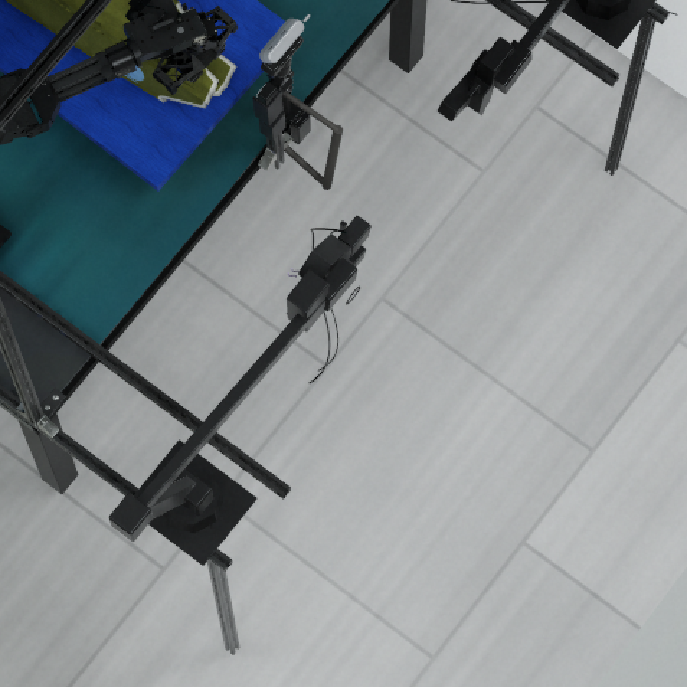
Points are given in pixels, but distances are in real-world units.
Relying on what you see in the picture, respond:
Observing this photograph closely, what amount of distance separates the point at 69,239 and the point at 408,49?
1.038 m

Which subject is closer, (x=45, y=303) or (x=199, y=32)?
(x=199, y=32)

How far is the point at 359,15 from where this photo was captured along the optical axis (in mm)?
4686

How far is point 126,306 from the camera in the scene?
178.27 inches

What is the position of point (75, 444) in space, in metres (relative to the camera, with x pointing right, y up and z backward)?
(-0.431, -0.162, -4.438)

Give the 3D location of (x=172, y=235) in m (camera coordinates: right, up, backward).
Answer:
(-0.283, 0.179, -4.565)

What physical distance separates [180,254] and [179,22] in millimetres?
468

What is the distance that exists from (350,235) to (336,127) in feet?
0.739

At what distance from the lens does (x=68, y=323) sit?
450.0 centimetres

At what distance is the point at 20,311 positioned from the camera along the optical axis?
14.852 ft

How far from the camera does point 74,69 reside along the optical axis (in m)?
4.229

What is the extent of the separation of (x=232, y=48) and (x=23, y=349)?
609 millimetres

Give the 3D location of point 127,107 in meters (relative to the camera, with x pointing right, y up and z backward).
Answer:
(-0.357, 0.390, -4.559)

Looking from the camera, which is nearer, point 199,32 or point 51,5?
point 199,32

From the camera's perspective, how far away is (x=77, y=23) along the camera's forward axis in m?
3.489

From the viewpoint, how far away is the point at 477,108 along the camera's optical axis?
4.418 m

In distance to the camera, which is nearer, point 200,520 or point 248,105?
point 200,520

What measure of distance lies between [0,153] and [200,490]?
0.720 m

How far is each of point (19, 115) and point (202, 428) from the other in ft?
1.804

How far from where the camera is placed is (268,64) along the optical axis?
436.0 cm

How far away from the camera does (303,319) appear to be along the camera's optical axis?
168.87 inches
